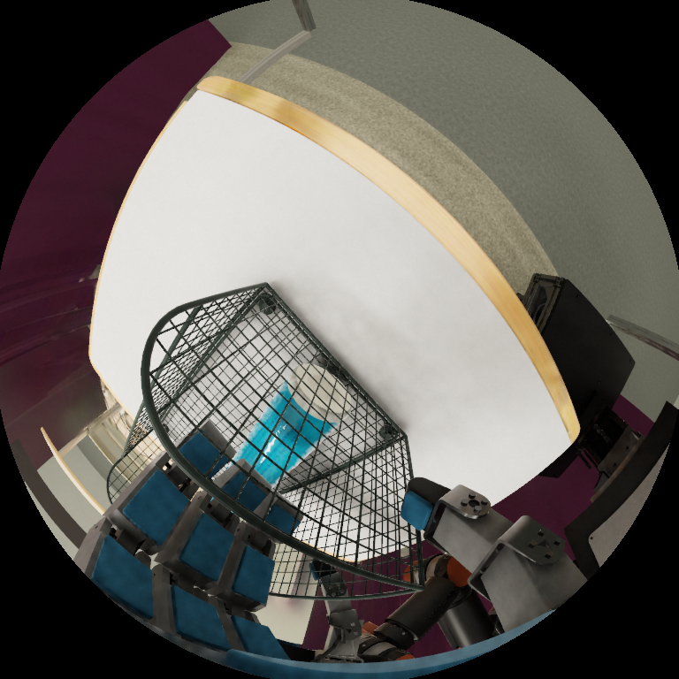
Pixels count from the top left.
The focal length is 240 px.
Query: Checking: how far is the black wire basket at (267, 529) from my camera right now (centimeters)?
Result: Close to 6.1 cm.
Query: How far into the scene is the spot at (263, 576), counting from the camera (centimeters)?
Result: Somewhere near 7.9 cm.
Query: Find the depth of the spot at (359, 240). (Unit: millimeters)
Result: 183 mm.
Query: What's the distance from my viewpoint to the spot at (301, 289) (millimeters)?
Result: Somewhere near 202 mm.
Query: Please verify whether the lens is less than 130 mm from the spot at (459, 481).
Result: No.
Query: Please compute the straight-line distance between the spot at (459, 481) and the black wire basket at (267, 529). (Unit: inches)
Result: Around 11.8 in, point to point.
